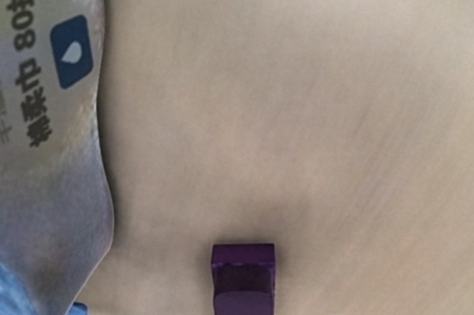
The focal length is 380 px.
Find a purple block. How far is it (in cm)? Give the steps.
Pixel: (242, 278)
Edge pixels: (212, 302), (274, 302)
Size in the image = 274 − 212 = 62 px
Actual size ≈ 2.9 cm
Distance = focal length × actual size ÷ size in the image = 380 × 2.9 ÷ 62 = 17.8 cm
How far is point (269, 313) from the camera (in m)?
0.18
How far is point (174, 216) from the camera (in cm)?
18.4
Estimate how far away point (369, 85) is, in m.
0.14
